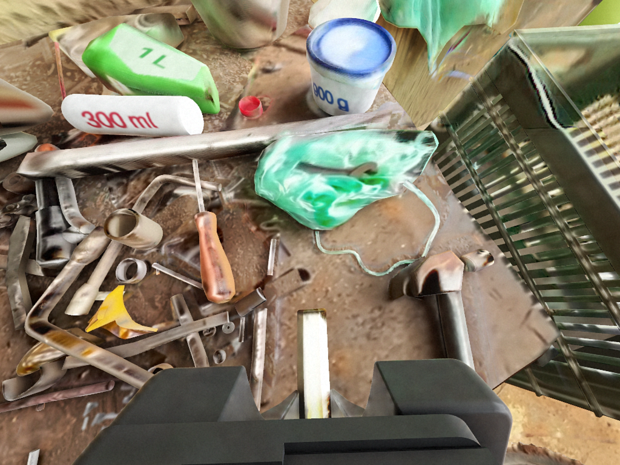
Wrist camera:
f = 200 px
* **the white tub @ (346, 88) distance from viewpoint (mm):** 277
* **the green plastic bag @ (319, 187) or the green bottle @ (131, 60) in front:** green plastic bag
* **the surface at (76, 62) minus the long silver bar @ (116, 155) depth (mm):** 70
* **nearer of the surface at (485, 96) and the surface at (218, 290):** surface at (218, 290)
